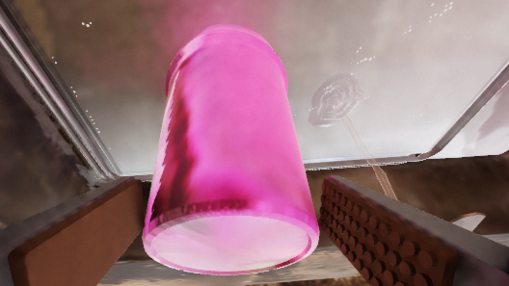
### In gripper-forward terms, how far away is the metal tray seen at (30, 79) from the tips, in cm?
approx. 13.0 centimetres

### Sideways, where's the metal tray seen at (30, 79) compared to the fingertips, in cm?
left by 18.5 centimetres

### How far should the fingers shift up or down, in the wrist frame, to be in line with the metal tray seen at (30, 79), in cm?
up by 7.0 centimetres

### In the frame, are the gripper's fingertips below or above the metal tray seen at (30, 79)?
below

